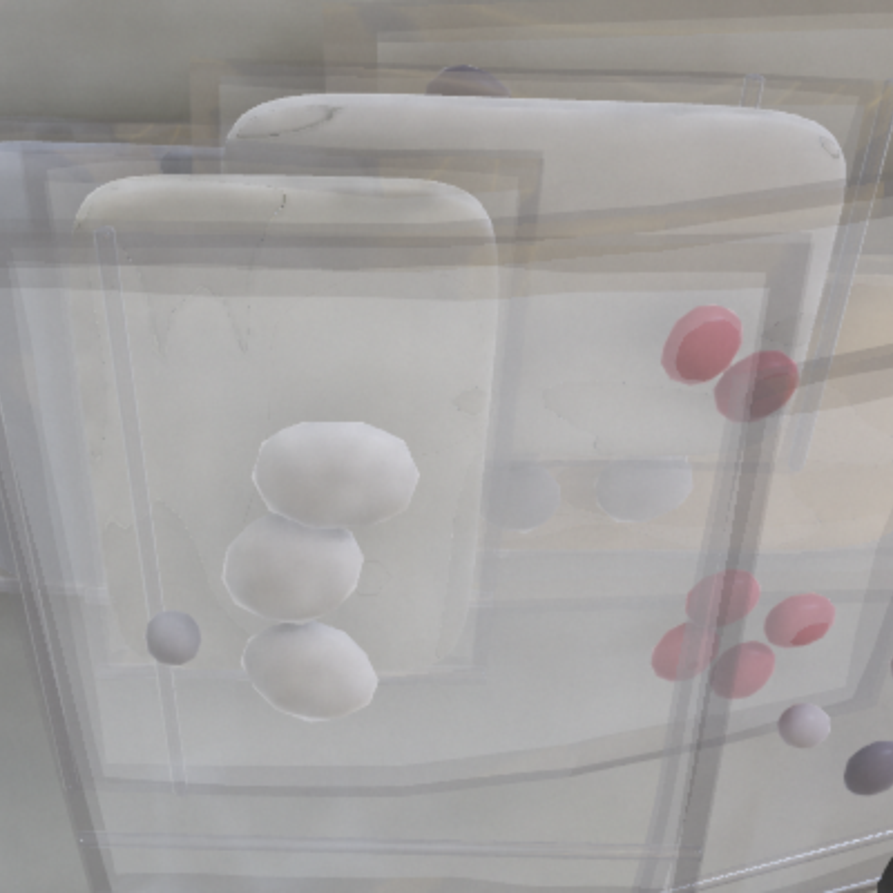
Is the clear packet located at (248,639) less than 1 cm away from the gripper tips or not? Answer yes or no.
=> No.
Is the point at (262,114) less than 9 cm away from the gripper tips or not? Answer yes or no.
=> Yes.
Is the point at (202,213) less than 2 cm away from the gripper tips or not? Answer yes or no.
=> No.
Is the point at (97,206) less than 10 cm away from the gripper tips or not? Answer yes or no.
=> Yes.
